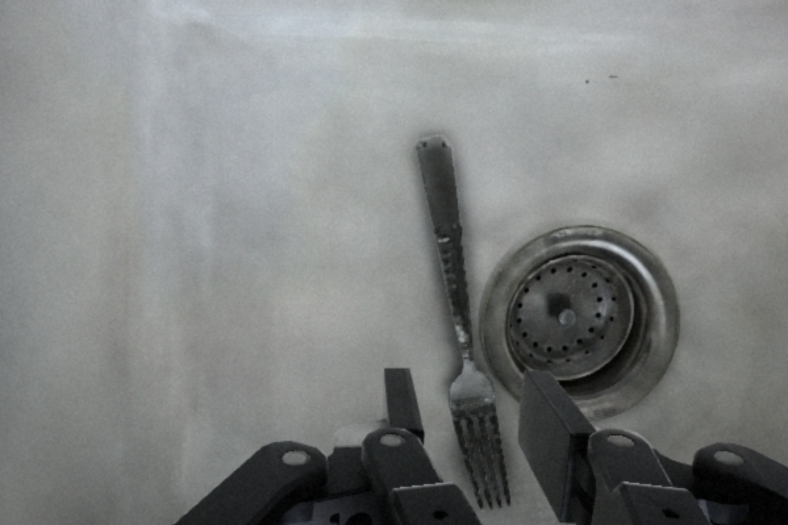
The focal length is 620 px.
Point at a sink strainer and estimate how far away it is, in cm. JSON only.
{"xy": [580, 321], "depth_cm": 39.5}
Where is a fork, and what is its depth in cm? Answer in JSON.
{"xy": [442, 180], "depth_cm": 34.0}
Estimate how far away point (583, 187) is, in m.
0.350
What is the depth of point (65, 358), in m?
0.275
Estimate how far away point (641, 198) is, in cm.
35.1
